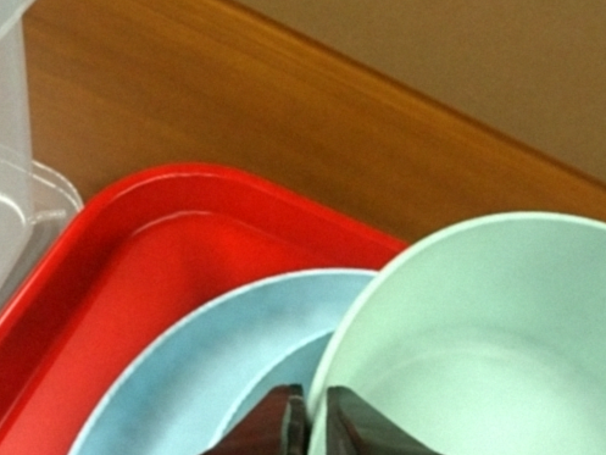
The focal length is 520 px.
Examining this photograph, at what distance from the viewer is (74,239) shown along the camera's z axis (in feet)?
0.559

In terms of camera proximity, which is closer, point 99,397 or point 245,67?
point 99,397

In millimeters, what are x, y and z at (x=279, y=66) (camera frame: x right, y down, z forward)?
(-12, -82, 275)

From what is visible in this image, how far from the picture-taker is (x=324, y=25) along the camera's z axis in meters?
0.288

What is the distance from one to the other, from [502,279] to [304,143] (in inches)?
5.63

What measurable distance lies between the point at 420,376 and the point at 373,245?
0.077m

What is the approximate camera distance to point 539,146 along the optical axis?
0.295 metres

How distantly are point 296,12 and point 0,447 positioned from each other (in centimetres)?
24.4

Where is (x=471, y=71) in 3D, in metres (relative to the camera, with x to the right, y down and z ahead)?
(0.087, -0.080, 0.278)

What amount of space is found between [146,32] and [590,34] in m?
0.208

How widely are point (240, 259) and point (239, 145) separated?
0.062 metres

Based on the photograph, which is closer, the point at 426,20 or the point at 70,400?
the point at 70,400

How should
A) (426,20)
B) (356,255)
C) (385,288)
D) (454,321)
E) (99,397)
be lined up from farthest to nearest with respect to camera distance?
(426,20)
(356,255)
(99,397)
(454,321)
(385,288)

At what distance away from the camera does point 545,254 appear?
0.119 m

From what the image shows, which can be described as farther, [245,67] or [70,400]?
[245,67]

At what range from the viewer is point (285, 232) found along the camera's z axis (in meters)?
0.207

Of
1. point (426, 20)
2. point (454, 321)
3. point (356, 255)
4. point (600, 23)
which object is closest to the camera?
point (454, 321)

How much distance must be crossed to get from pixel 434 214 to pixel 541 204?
0.066m

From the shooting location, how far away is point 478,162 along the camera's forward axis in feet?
0.906

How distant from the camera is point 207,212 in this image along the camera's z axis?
8.11 inches

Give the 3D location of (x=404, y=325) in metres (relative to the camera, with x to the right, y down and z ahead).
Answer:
(0.025, 0.024, 0.125)

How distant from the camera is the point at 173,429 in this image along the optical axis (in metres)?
0.155

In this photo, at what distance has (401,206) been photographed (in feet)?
0.802
